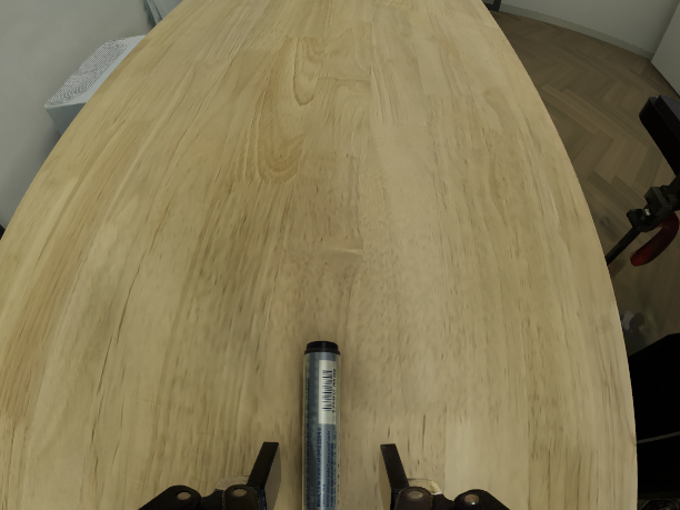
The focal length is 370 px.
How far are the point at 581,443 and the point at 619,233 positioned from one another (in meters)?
1.285

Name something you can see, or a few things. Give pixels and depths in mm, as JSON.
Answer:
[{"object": "marker", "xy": [317, 451], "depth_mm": 151}]

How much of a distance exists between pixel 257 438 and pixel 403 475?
8.5cm

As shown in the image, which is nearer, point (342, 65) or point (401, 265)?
point (401, 265)

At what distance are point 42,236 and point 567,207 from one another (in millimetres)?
430

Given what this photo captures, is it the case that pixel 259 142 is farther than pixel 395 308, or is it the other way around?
pixel 259 142

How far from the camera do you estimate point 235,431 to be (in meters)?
0.172

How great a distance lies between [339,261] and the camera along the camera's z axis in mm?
225

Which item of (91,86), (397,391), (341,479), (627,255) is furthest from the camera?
(627,255)

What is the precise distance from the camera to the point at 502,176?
26.6 cm

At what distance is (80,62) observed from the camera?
83.3 centimetres

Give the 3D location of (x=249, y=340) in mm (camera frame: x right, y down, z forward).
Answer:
(-51, 48, 198)

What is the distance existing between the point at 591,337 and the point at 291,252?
0.207m

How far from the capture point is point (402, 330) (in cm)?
20.2

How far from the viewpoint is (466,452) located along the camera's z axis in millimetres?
166

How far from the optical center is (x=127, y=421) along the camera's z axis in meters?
0.169

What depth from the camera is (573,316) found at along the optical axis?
0.674 feet

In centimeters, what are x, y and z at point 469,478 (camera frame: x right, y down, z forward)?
(6.8, 11.7, 15.9)
